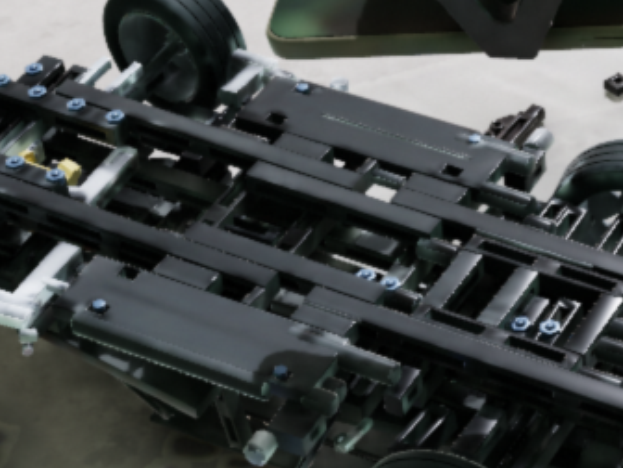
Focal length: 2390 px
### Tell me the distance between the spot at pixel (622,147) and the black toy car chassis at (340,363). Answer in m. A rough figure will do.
0.12

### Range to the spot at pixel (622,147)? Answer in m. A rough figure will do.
0.73

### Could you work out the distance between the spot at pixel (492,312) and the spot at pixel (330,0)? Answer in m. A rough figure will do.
0.11

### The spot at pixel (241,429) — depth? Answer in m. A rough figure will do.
0.76

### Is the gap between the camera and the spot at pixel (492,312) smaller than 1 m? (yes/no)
Yes

